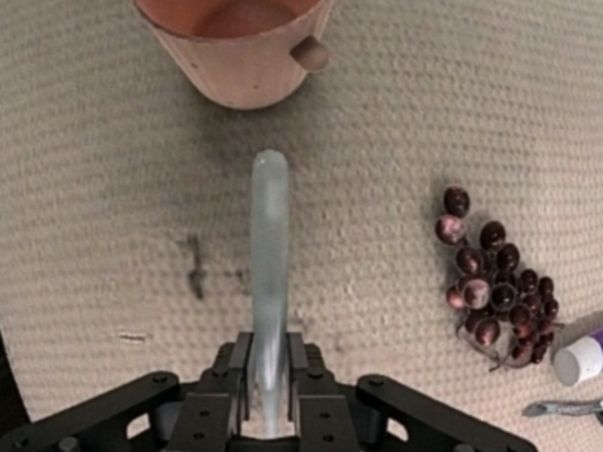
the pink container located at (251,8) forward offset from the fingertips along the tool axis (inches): 2.6
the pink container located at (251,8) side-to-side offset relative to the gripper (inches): left: 0.5
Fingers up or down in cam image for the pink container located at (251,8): up
